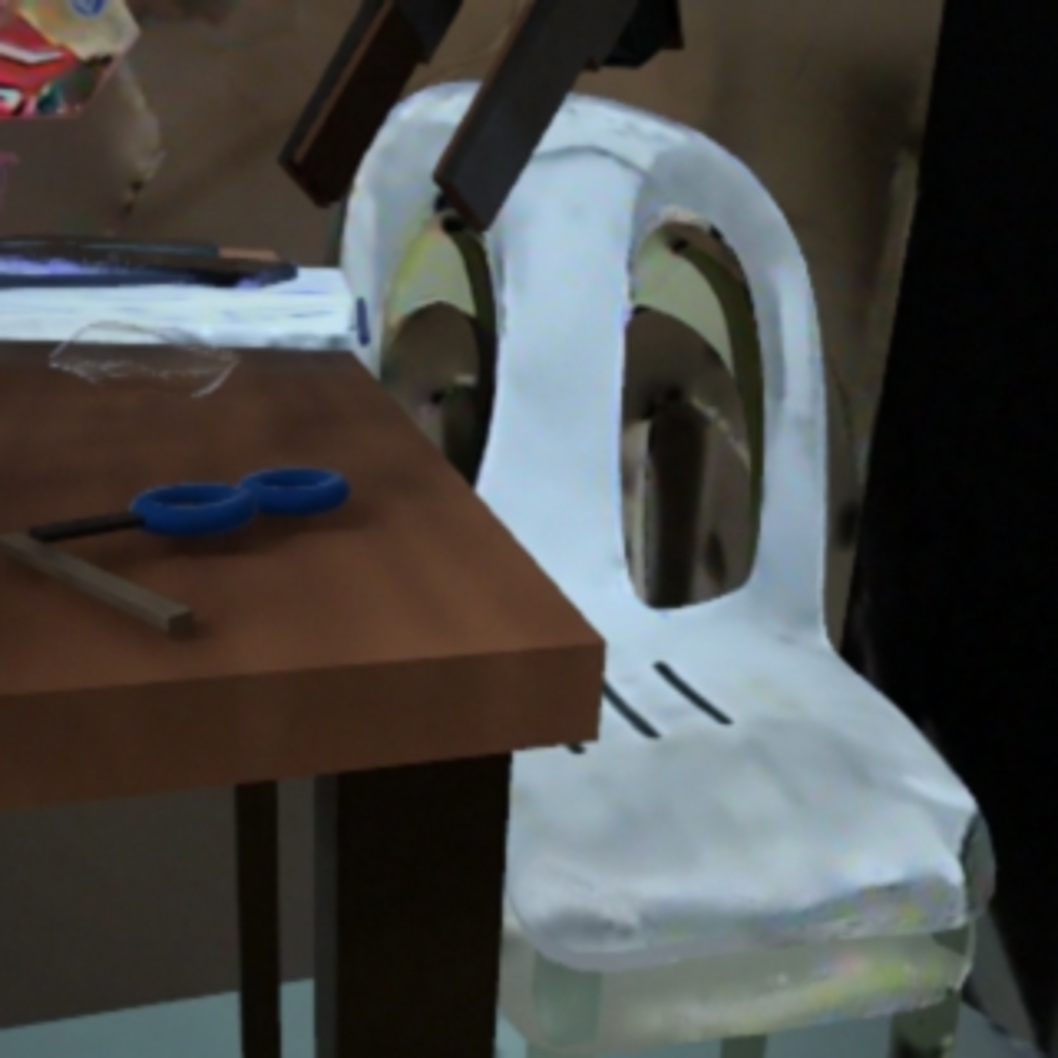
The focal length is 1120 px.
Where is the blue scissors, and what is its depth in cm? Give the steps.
Pixel: (213, 514)
Edges: (30, 536), (346, 484)
Size in pixels = √((346 − 30)² + (536 − 484)²) = 320 px
Physical size ≈ 7.0 cm
Distance from the camera = focal length × physical size / size in pixels = 1120 × 7.0 / 320 = 24.5 cm
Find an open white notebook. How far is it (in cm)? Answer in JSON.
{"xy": [325, 319], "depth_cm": 49.2}
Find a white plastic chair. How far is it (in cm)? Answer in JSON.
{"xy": [791, 742], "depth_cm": 71.5}
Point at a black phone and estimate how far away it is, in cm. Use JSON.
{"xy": [84, 262], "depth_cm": 58.2}
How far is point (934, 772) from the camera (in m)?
0.77
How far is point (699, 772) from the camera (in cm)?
68.1
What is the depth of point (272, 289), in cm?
58.2
